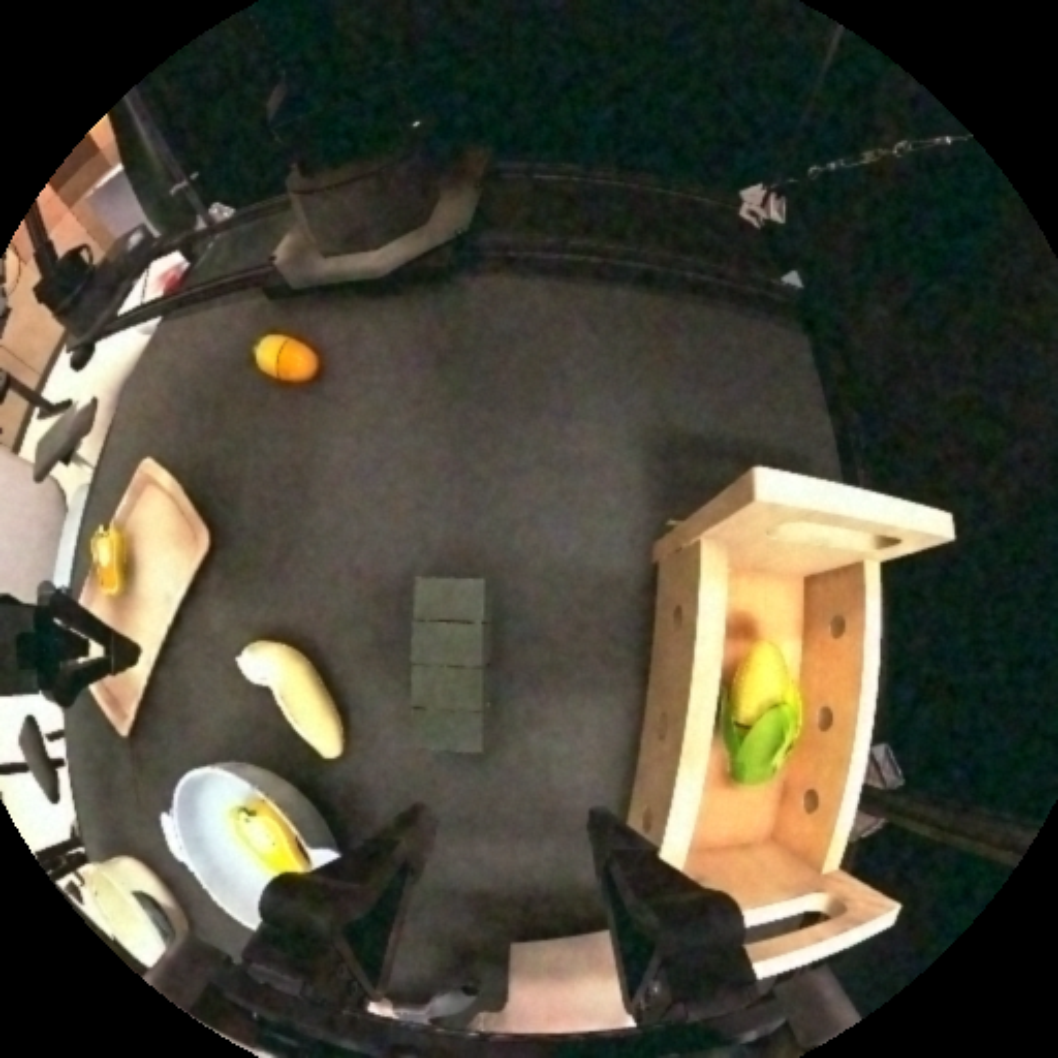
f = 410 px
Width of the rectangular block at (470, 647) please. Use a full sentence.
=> The rectangular block at (470, 647) has a width of 2.1 cm.
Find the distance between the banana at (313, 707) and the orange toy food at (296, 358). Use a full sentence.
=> The Euclidean distance from the banana at (313, 707) to the orange toy food at (296, 358) measures 23.8 cm.
